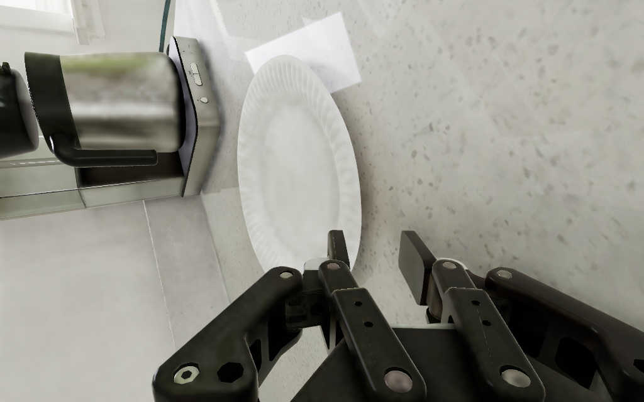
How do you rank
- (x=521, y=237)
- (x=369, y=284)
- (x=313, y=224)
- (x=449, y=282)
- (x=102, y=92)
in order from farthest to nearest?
(x=102, y=92) → (x=313, y=224) → (x=369, y=284) → (x=521, y=237) → (x=449, y=282)

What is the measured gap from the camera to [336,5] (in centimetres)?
21.0

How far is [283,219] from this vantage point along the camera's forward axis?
12.69 inches

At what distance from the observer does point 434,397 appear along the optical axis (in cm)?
6.8

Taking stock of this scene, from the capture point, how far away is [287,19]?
263 millimetres

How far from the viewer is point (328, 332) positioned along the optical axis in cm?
11.6

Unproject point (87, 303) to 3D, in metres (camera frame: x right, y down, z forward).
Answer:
(-0.387, 0.168, 0.508)

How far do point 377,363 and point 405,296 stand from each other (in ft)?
0.456

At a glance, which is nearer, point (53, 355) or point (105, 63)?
point (105, 63)

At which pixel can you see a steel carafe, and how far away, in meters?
[129, 108], 0.418 meters

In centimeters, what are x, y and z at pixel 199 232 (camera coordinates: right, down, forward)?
(-24.6, 6.2, 61.6)

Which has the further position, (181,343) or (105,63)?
(181,343)

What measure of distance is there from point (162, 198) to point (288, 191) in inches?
16.57

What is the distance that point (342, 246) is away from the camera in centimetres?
14.1

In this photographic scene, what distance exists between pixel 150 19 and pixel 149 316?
2.495ft

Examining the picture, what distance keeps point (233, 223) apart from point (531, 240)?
423 mm

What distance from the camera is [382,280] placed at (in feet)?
0.703

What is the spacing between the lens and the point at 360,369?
0.231 feet
